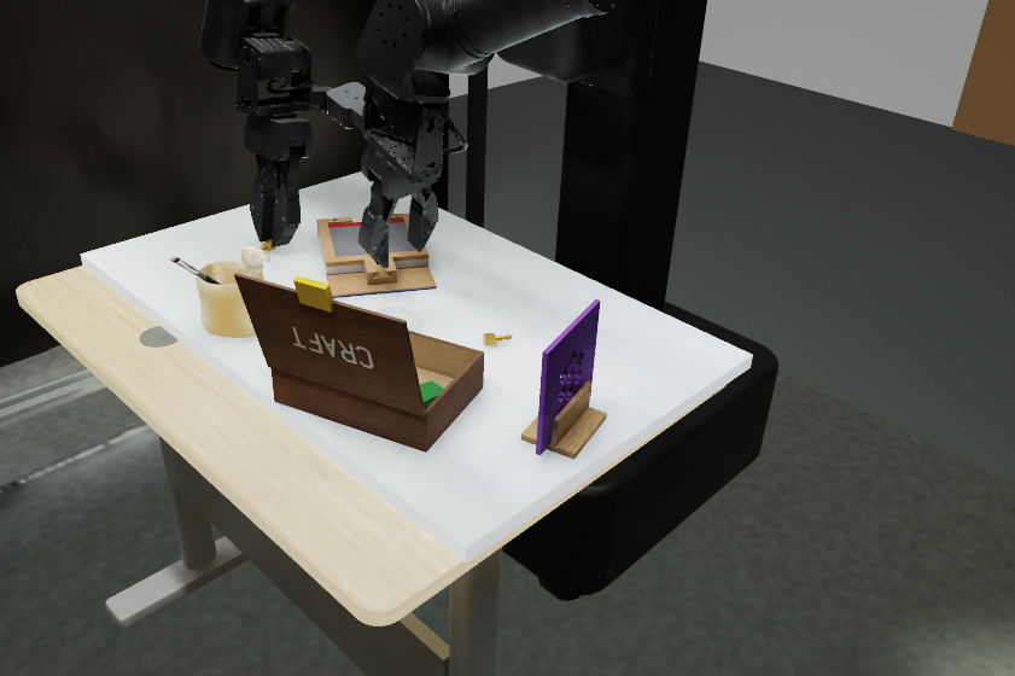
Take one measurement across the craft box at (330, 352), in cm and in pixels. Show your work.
Real size ≈ 25.0 cm
Endpoints: (253, 326), (473, 400)
Size in the image = sqrt((473 - 253)^2 + (400 - 326)^2) = 232 px
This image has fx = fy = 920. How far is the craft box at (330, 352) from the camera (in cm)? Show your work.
Depth = focal length * real size / size in the image = 920 * 25.0 / 232 = 99.1 cm
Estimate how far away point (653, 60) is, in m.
1.44
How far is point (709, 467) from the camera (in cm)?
168.2
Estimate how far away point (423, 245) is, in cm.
121.6
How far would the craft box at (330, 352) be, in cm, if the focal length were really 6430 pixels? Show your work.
Depth = focal length * real size / size in the image = 6430 * 25.0 / 232 = 692.9 cm
